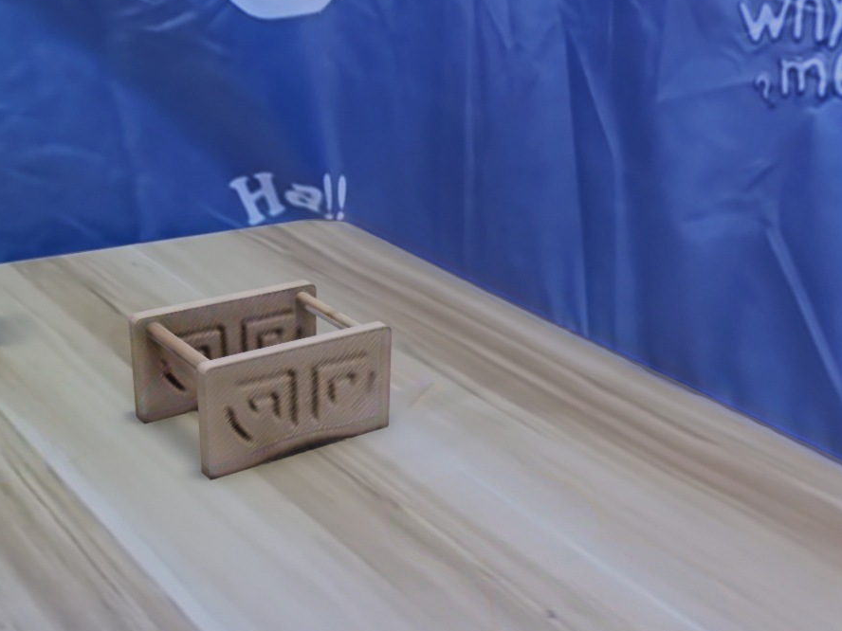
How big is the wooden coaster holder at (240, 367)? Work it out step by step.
Actual size ≈ 13.7 cm
Edges: (134, 404), (390, 353)
Apparent size = √((390 − 134)² + (404 − 353)²) = 261 px
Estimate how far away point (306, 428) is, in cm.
58.6
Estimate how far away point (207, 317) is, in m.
0.605
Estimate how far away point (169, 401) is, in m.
0.609
